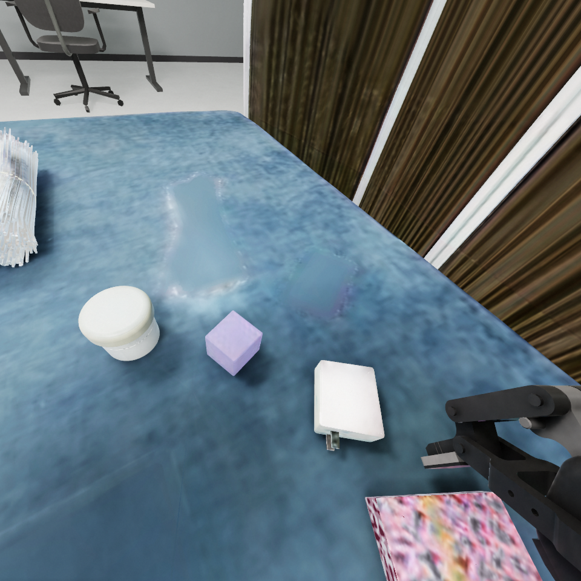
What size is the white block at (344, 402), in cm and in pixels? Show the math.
Real size ≈ 5.2 cm
Opposite edges: (314, 407), (378, 397)
Apparent size = √((378 - 314)² + (407 - 397)²) = 65 px
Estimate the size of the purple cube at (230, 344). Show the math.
Real size ≈ 5.0 cm
Opposite edges: (214, 361), (250, 323)
Apparent size = √((250 - 214)² + (361 - 323)²) = 52 px
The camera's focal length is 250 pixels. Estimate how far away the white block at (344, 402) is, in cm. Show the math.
Depth = focal length × real size / apparent size = 250 × 5.2 / 65 = 20.0 cm
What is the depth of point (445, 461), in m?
0.151
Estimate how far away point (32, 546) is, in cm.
15.0
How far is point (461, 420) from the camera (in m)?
0.140
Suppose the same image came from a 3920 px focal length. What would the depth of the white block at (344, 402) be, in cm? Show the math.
Depth = focal length × real size / apparent size = 3920 × 5.2 / 65 = 313.6 cm
